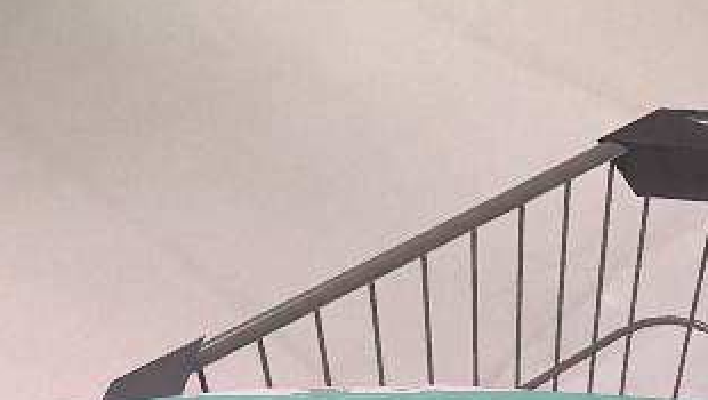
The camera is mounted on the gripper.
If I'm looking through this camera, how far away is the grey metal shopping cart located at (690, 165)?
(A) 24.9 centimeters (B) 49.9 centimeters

B

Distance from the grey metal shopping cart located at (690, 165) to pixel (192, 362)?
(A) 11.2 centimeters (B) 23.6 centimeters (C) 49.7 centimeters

B

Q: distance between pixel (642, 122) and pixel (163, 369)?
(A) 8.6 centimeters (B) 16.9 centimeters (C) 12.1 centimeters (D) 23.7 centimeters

D

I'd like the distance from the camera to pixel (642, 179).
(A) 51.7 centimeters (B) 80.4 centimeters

A

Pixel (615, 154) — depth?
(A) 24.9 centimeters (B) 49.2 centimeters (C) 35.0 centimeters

B

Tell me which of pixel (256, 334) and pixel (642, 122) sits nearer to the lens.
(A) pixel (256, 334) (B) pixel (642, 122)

A

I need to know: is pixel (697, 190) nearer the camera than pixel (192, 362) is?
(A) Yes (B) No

B

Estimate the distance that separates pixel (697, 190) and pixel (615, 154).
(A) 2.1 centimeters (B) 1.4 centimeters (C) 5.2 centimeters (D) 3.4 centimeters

C

